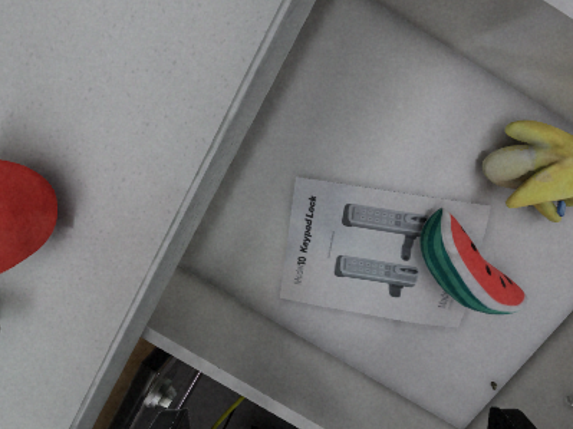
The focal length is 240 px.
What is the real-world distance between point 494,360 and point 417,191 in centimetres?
23.5

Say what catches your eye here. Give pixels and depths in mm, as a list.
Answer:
- toy watermelon (457,276): 216 mm

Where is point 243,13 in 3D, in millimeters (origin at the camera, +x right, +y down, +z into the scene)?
(-17, -89, 106)

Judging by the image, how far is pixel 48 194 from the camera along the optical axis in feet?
0.425

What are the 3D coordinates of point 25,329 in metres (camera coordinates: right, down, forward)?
(-0.151, 0.066, 0.168)

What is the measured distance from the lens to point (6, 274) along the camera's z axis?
0.161m

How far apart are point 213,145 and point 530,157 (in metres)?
0.266

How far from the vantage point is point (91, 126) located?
131mm

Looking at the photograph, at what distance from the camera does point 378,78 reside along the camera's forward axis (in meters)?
0.237

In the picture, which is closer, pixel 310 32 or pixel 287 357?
pixel 310 32

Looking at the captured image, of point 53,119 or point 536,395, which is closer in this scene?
point 53,119

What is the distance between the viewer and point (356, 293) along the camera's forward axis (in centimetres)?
28.8

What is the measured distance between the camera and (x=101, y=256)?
0.483 feet

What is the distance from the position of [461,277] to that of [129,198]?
26.7cm

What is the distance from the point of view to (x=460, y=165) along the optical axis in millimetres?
240

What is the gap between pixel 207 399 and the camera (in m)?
1.324

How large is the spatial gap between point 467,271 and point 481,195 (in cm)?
9.3

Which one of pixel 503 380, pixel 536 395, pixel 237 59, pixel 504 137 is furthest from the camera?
pixel 503 380
